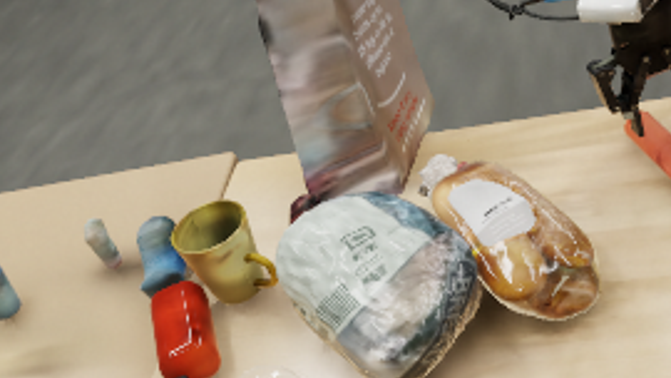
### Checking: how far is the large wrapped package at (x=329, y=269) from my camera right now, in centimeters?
107.3

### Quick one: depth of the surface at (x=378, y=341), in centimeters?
100.0

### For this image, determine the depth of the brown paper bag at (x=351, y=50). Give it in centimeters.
121.5

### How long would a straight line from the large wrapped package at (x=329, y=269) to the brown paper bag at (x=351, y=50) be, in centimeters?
28.2

